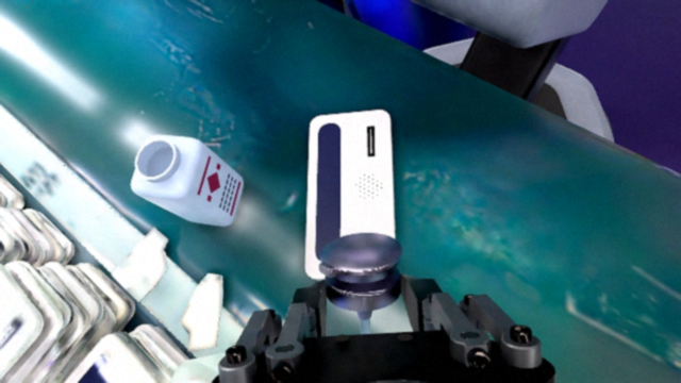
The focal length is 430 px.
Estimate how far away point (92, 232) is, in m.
0.431
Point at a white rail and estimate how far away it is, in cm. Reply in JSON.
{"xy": [33, 159], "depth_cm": 47.8}
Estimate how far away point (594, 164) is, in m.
0.362
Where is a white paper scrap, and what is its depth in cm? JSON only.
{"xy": [206, 315], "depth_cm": 37.6}
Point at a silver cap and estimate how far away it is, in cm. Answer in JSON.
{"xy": [354, 273], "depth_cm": 20.2}
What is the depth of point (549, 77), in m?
0.906
